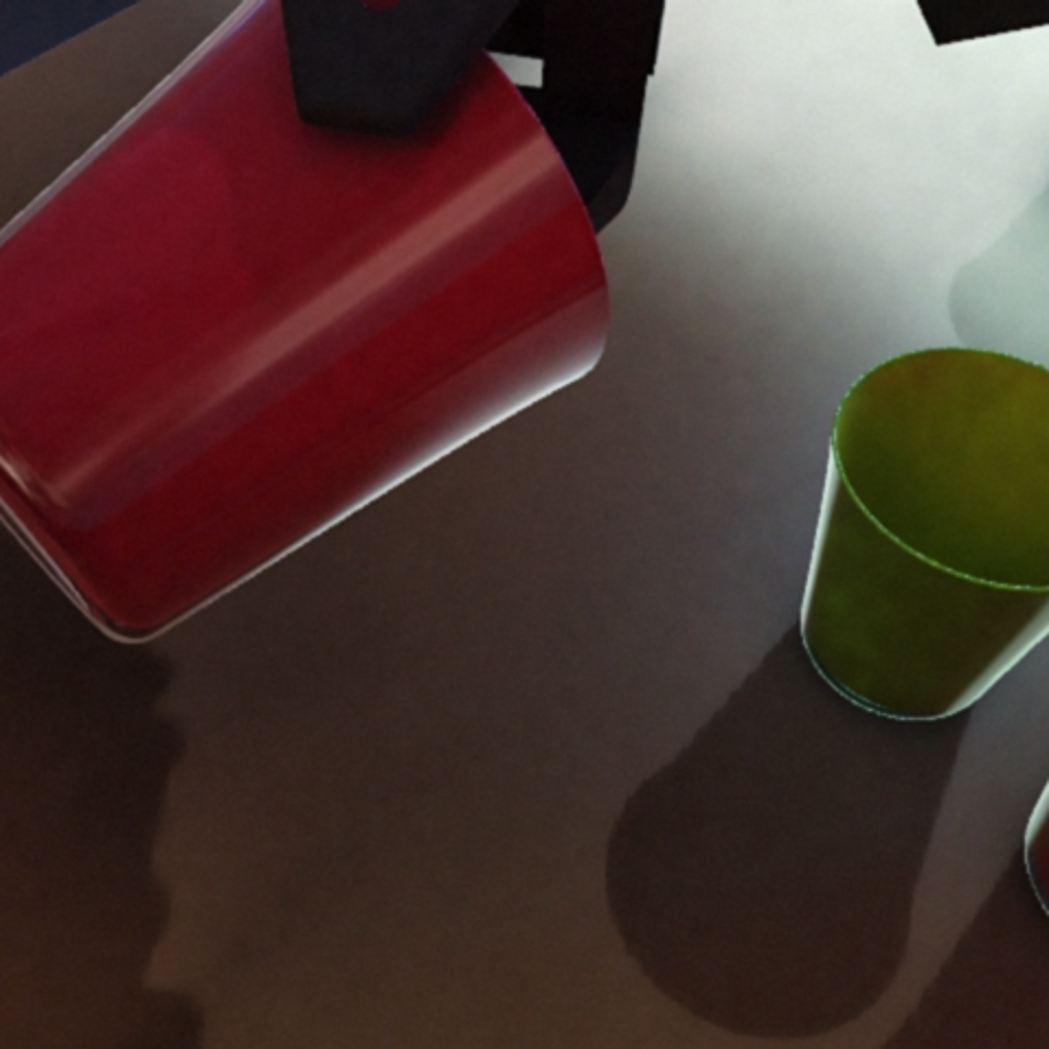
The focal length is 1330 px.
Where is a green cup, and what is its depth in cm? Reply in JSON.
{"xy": [975, 532], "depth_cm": 37.7}
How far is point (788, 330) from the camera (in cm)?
46.4
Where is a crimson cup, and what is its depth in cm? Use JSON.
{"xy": [312, 301], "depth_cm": 16.7}
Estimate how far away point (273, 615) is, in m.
0.39
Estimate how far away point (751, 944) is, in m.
0.33
